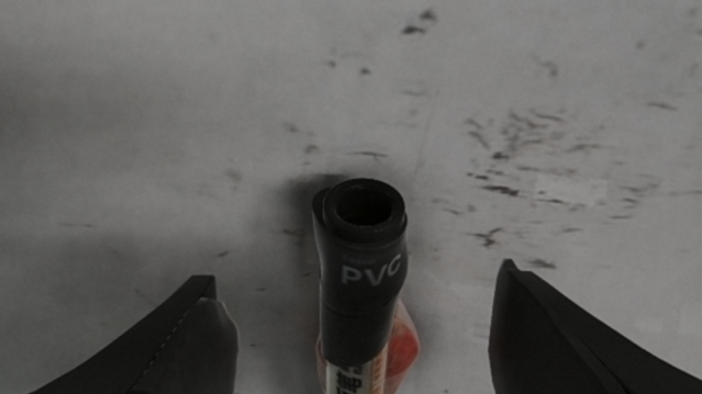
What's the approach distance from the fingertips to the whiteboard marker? Approx. 1.1 cm
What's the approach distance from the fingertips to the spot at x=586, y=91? Approx. 2.7 cm
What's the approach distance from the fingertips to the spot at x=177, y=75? Approx. 2.6 cm
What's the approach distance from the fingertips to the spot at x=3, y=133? Approx. 3.2 cm
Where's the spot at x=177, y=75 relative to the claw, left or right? Left
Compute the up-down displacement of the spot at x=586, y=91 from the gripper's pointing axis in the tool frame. Up by 3.9 cm
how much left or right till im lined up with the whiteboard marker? Left by 0.2 cm
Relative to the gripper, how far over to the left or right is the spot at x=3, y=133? Left by 8.2 cm
